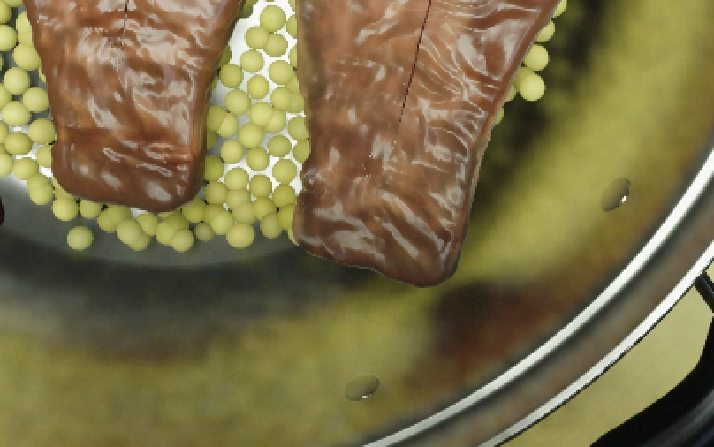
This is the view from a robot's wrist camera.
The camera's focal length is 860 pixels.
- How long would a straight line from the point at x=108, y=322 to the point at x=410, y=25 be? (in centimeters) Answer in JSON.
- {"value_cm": 10.8}
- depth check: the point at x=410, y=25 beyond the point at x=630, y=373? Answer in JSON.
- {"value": false}
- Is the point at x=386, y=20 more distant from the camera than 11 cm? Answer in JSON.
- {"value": true}
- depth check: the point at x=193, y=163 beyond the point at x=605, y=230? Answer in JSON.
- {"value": true}
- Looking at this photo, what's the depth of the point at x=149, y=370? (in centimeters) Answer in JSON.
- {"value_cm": 21.3}
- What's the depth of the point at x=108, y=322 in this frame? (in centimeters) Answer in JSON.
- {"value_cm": 22.3}
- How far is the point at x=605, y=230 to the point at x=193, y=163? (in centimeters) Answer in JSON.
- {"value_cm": 10.0}
